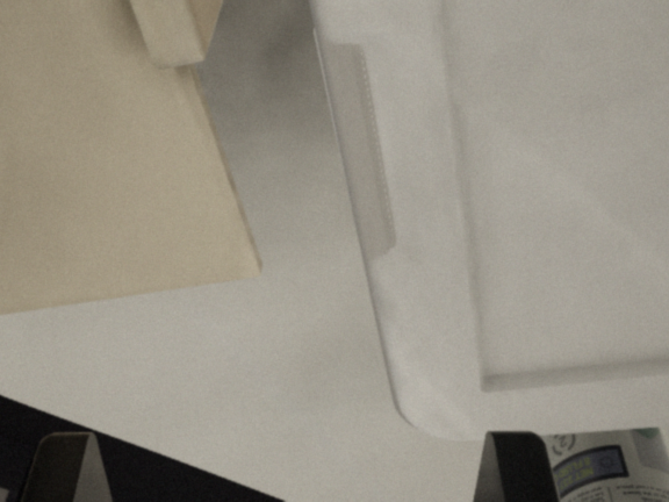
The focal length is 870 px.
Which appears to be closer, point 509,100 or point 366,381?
point 509,100

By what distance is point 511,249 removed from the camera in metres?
0.214

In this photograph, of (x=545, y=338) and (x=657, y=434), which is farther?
(x=657, y=434)

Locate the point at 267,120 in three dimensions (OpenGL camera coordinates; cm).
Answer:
(-2.5, 4.9, -32.3)

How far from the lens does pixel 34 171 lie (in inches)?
7.10

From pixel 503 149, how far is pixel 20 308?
119 mm

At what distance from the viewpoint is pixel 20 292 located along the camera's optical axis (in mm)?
202

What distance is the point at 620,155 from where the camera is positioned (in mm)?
197

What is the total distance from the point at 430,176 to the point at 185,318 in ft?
0.709

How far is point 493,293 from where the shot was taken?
0.223 metres

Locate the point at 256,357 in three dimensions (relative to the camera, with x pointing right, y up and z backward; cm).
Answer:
(-3.6, -4.9, -40.1)

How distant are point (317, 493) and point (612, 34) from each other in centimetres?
34.0

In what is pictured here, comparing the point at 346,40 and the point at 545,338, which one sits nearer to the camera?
the point at 346,40

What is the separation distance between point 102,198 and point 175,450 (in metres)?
0.286

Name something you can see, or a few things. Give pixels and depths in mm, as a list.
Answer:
- white plastic bin (367, 209): 204 mm

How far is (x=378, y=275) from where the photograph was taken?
21.4 centimetres

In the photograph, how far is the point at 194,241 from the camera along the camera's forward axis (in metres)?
0.191

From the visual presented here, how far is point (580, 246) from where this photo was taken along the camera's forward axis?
213 mm
